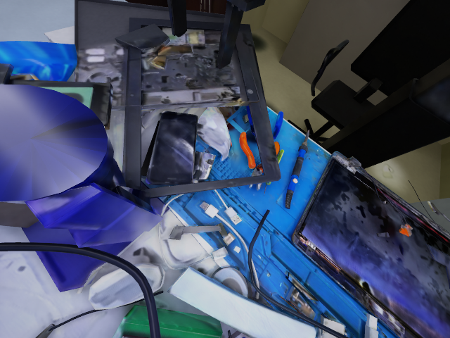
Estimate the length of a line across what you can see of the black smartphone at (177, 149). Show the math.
Real size ≈ 6.5 cm
Opposite edges: (153, 147), (195, 151)
Apparent size = √((195 − 153)² + (151 − 147)²) = 42 px
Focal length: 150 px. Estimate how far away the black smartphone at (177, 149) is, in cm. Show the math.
Distance = focal length × real size / apparent size = 150 × 6.5 / 42 = 23.2 cm
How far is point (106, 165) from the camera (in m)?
0.082
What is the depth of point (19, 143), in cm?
6.2
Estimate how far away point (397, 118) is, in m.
0.393
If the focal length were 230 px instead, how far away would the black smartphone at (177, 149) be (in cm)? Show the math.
Distance = focal length × real size / apparent size = 230 × 6.5 / 42 = 35.6 cm
